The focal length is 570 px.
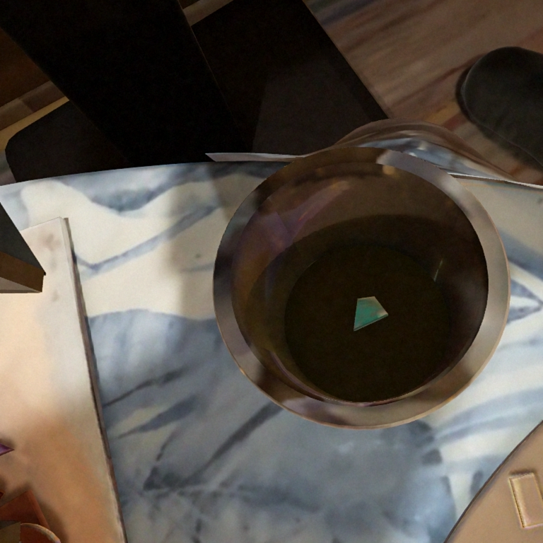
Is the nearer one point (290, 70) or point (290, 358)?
point (290, 358)

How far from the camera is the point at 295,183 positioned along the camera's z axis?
17.4 centimetres

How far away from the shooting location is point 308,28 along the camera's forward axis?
91.6 cm

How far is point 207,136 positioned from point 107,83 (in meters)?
0.193

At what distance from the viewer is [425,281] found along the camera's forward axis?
0.244 m

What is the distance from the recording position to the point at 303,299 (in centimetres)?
25.1

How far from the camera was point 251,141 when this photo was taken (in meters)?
0.882

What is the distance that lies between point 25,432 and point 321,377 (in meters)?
0.136

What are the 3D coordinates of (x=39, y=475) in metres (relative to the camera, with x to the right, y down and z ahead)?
(-0.102, 0.090, 0.253)

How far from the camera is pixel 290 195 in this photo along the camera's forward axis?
0.179m

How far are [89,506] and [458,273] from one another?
18.0cm

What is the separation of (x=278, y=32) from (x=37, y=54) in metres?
0.497

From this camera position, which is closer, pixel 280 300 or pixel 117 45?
pixel 280 300

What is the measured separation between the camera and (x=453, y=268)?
199mm

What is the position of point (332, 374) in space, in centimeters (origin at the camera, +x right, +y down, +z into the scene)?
(2.6, 4.3, 24.1)

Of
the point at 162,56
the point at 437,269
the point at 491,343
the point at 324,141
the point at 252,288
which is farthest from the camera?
the point at 324,141

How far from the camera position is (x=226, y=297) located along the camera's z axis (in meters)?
0.167
